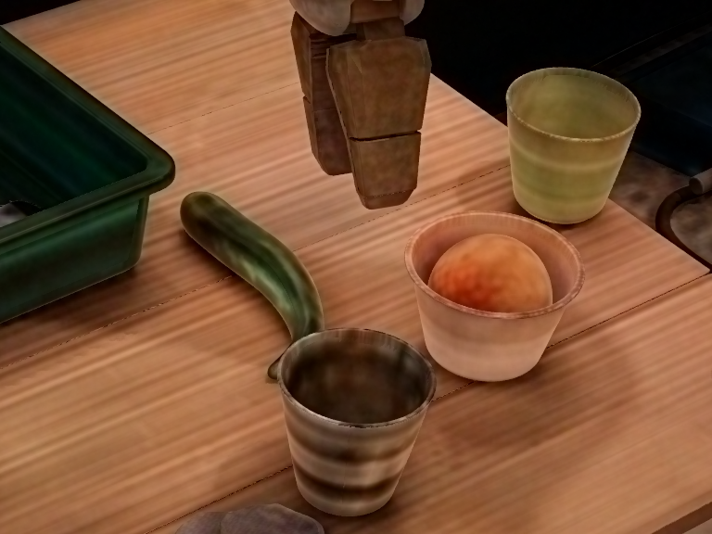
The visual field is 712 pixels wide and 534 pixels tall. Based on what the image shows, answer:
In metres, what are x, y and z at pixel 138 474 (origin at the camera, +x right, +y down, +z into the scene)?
(-0.111, 0.106, 1.417)

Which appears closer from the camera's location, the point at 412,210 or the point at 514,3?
the point at 412,210

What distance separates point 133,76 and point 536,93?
0.259 meters

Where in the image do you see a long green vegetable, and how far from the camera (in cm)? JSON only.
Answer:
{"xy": [277, 281], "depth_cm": 152.6}

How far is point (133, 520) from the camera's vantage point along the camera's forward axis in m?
1.388

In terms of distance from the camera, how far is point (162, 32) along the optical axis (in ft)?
5.801

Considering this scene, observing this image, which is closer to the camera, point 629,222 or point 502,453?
point 502,453

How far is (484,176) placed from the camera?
166.6cm

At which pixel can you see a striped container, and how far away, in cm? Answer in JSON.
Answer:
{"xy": [358, 385], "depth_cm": 142.1}

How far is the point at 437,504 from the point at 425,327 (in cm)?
12.0

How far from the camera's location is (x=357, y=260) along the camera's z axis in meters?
1.585

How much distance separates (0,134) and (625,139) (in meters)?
0.366

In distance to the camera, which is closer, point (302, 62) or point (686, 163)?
point (302, 62)

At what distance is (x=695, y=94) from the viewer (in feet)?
8.231

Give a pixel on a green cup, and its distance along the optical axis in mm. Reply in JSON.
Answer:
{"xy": [550, 116], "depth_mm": 1652}

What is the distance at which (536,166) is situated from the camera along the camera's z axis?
160.1 cm

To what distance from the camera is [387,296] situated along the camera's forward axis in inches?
61.40

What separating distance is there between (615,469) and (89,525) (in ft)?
0.915

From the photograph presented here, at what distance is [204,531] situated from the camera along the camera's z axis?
1.381 metres

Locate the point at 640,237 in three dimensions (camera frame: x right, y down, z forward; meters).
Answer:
(0.167, -0.017, 1.628)
